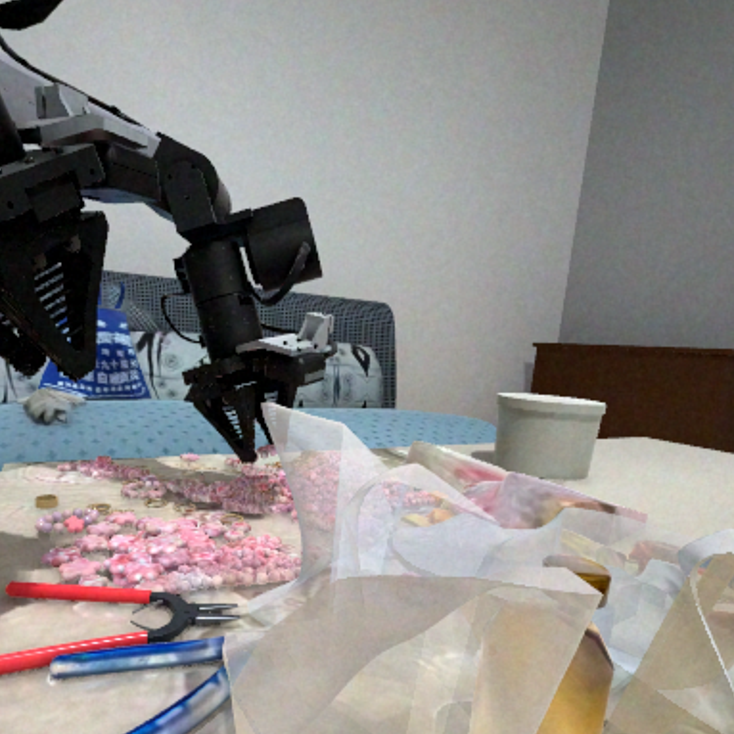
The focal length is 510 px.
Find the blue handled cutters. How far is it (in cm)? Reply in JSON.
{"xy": [190, 715], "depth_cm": 22.5}
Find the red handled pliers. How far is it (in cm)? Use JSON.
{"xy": [37, 660], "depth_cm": 25.8}
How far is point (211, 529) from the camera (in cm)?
44.5
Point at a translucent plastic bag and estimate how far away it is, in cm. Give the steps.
Location: (393, 662)
Edges: (235, 729), (545, 713)
Apparent span = √((545 - 235)² + (729 - 713)²) = 310 px
Actual span ≈ 9.8 cm
Depth = focal length · actual span / apparent span = 510 · 9.8 / 310 = 16.1 cm
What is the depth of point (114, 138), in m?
0.257
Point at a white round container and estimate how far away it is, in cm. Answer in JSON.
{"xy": [533, 434], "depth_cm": 76.0}
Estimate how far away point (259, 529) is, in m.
0.474
